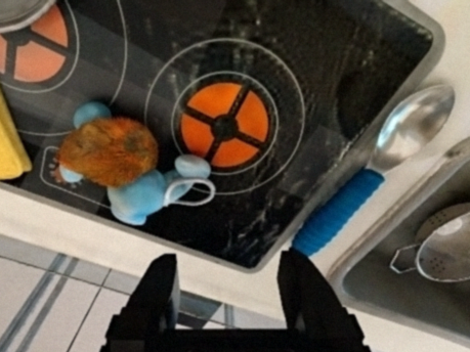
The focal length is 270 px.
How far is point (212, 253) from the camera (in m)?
0.208
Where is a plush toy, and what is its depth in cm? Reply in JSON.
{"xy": [90, 146], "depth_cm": 13.0}
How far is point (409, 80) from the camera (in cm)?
14.2
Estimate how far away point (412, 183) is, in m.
0.180
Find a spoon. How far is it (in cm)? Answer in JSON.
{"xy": [430, 119], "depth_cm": 15.5}
